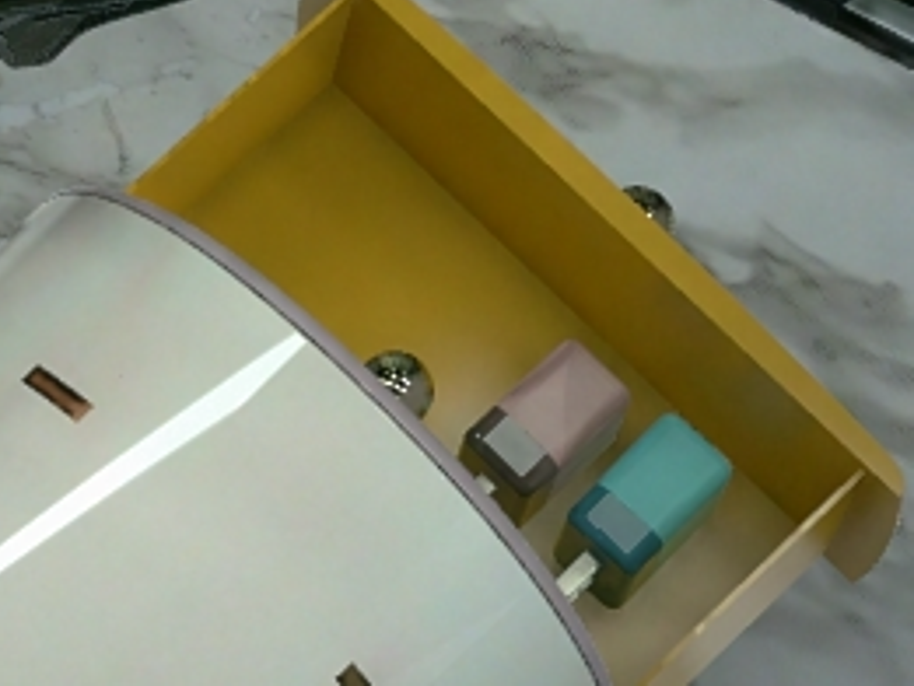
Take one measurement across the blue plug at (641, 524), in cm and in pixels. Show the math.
True size ~ 3.1 cm
Edge pixels: (598, 483), (672, 553)
Size in the image = sqrt((672 - 598)**2 + (553 - 483)**2) = 102 px
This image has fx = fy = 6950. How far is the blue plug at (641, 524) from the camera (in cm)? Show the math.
Distance = focal length * true size / size in the image = 6950 * 3.1 / 102 = 211.2 cm
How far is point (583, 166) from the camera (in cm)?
198.2
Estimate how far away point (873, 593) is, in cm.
212.0
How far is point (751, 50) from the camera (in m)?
2.186
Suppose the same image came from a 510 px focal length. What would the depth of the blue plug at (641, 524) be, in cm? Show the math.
Distance = focal length * true size / size in the image = 510 * 3.1 / 102 = 15.5 cm
